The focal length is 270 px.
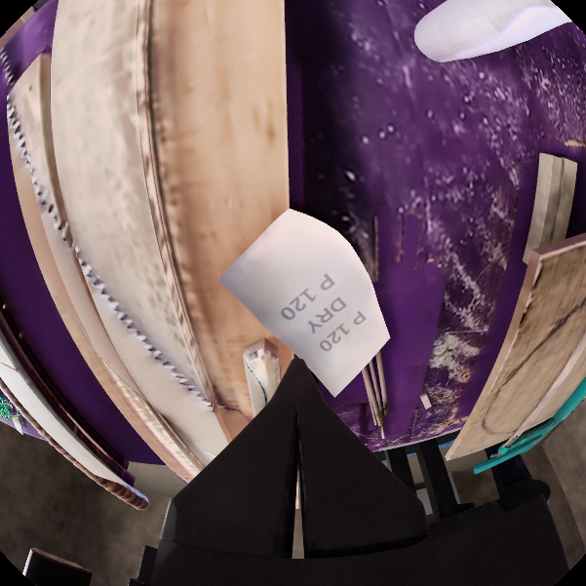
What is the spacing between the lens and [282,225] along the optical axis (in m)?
0.11

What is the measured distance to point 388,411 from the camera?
0.675 ft

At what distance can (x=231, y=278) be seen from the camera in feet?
0.39

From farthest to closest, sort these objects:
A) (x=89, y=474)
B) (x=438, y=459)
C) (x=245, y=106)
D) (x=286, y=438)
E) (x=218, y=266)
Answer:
1. (x=438, y=459)
2. (x=89, y=474)
3. (x=218, y=266)
4. (x=245, y=106)
5. (x=286, y=438)

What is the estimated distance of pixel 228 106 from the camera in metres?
0.09

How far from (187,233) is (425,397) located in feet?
0.71

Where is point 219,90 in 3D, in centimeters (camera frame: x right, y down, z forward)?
(-3.0, -8.3, 8.6)

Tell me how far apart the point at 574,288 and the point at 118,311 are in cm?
24.0

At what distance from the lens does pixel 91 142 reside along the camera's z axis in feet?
0.28

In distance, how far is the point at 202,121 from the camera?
0.302 feet

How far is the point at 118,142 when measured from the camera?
0.09 m

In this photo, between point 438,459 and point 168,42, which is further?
point 438,459

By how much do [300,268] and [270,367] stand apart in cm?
5.7

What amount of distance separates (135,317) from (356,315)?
12.5 centimetres

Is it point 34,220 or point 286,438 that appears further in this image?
point 34,220

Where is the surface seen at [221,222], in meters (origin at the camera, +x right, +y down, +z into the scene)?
(-0.032, -0.032, 0.115)

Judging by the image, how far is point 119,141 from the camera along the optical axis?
0.09m
